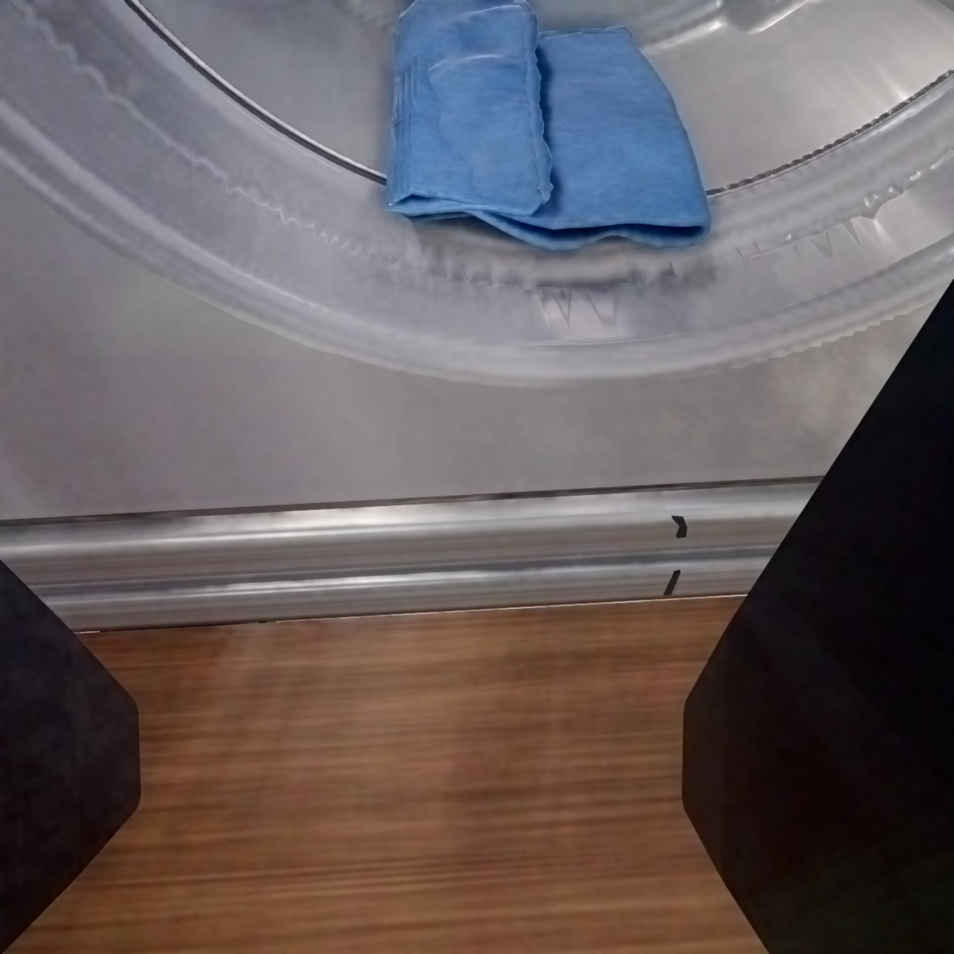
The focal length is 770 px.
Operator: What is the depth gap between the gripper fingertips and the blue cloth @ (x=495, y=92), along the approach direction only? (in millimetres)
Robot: 103 mm
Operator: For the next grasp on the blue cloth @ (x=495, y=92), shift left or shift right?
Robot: right
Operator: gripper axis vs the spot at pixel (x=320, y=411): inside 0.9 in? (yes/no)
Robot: no
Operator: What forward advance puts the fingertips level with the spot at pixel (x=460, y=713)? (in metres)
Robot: 0.116 m
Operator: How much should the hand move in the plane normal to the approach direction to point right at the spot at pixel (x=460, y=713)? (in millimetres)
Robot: right 3 mm, down 41 mm
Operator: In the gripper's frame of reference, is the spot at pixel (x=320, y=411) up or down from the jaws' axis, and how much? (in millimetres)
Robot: up 38 mm
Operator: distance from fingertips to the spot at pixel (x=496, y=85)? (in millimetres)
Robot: 154 mm
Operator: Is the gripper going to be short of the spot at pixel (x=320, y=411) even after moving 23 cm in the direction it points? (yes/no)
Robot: no
